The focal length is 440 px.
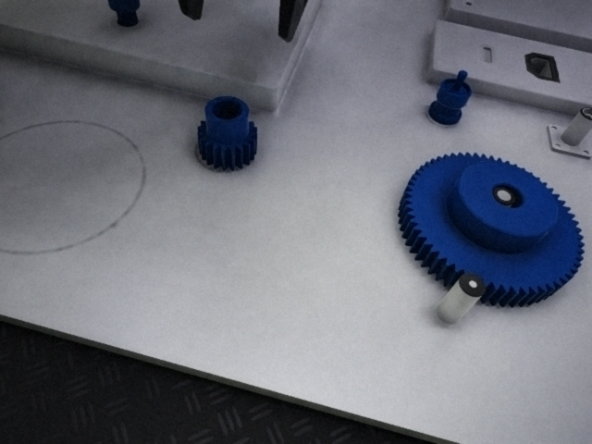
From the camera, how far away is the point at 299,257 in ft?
0.478

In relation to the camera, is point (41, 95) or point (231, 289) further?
point (41, 95)

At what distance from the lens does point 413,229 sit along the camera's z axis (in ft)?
0.481

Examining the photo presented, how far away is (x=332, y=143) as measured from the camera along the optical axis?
0.181 meters

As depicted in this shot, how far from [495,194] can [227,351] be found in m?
0.100

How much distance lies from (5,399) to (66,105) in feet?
0.375

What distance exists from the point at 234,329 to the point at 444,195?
0.285ft

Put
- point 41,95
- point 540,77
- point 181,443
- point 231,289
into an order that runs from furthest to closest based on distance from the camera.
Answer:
point 540,77
point 41,95
point 231,289
point 181,443

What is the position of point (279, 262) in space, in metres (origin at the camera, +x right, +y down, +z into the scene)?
(-0.005, 0.013, 0.144)

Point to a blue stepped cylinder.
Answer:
[447,92]

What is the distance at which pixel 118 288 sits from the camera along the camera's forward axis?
13.2cm

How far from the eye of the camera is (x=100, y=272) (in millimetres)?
135

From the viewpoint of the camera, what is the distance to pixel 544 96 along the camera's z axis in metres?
0.205

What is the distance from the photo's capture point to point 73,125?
17.2 cm

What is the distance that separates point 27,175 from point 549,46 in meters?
0.254

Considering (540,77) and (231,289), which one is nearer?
(231,289)

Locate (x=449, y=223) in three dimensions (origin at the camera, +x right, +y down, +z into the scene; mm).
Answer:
(52, 0, 149)

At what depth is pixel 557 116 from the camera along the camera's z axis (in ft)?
0.686
